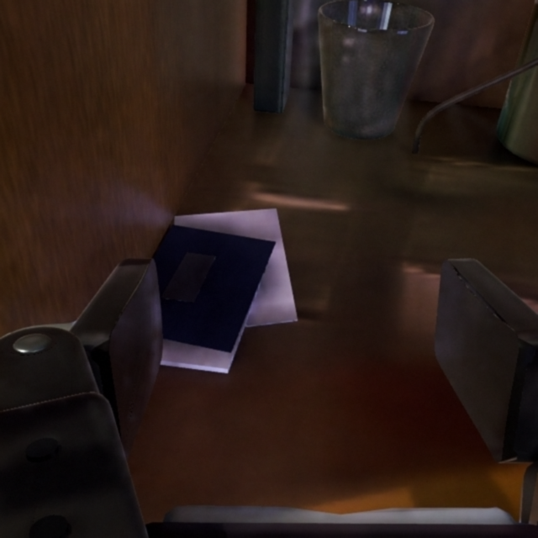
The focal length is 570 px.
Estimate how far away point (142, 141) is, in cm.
24.7
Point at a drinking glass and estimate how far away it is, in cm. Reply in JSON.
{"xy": [363, 48], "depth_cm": 34.4}
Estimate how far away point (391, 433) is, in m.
0.20
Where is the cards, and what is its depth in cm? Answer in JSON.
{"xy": [205, 305], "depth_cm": 24.8}
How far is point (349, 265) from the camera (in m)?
0.28
